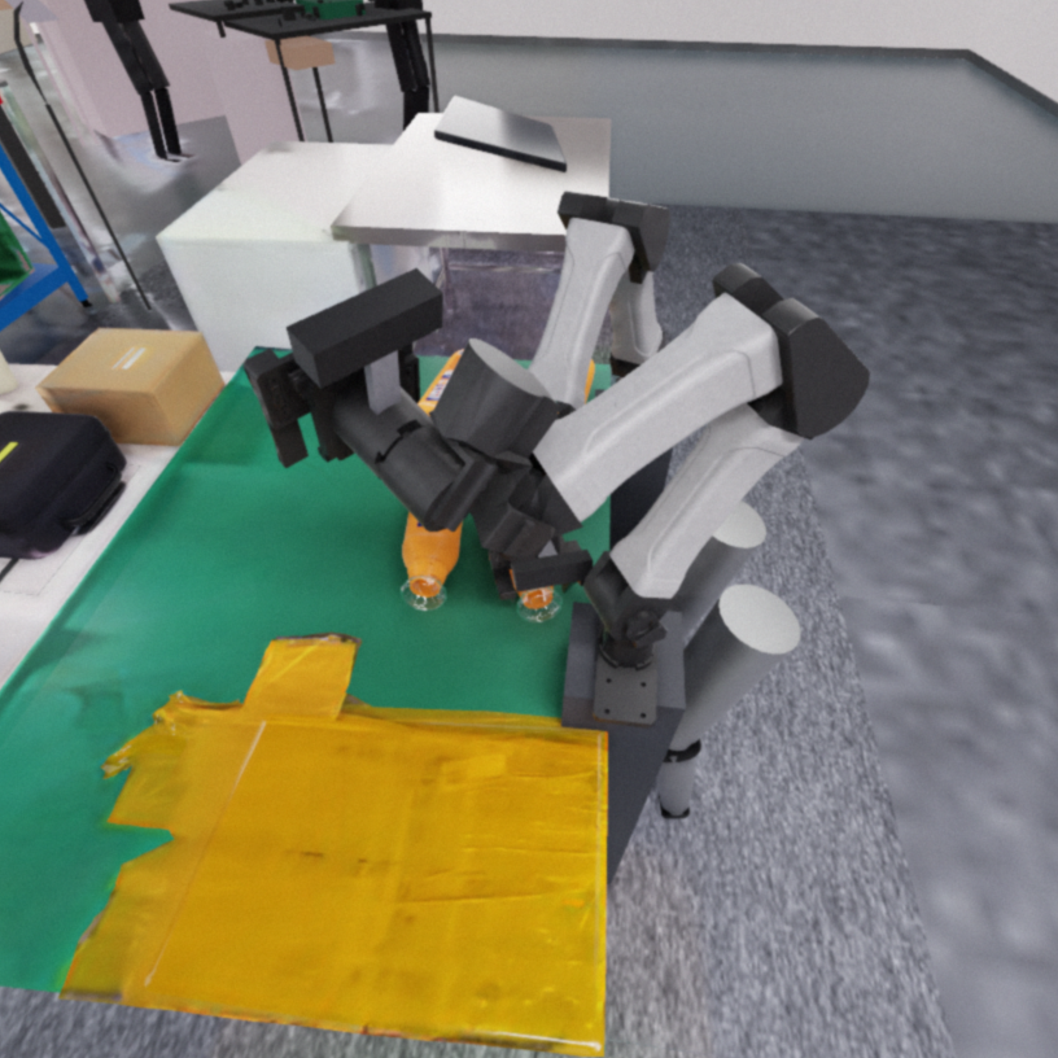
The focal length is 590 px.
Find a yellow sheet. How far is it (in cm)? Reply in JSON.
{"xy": [358, 838], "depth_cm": 65.7}
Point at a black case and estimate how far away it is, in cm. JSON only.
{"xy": [20, 460], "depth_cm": 93.4}
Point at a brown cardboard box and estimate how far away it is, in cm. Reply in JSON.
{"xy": [114, 385], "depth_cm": 103.3}
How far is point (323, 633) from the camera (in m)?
0.832
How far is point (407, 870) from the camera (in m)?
0.636
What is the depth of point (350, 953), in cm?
58.8
